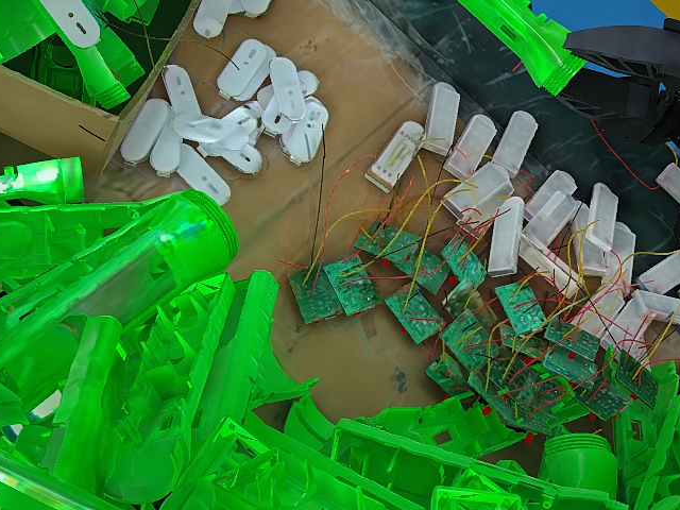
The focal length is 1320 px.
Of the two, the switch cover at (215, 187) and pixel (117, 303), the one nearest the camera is pixel (117, 303).
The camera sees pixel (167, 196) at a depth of 78.3 cm.
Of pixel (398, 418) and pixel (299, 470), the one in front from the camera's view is pixel (299, 470).
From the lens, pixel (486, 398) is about 80.6 cm away.
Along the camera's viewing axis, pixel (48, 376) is 70.7 cm out.
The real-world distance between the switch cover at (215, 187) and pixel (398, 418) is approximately 18.7 cm.
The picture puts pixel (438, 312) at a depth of 85.0 cm.
